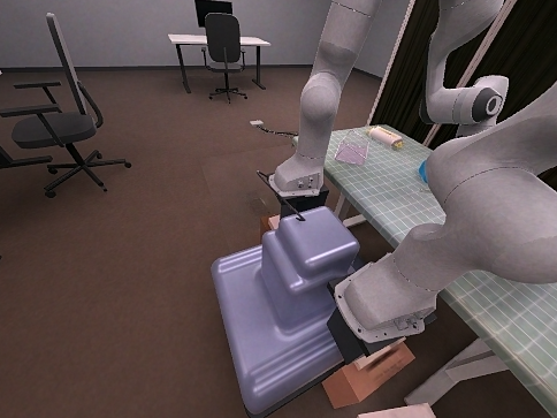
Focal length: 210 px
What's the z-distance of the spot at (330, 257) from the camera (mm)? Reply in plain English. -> That's 613 mm.
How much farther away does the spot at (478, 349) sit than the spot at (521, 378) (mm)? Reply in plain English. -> Close to 638 mm.
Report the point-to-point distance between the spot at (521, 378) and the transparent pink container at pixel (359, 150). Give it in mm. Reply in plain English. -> That's roughly 959 mm.
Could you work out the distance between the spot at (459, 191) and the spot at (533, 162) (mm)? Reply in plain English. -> approx 93 mm
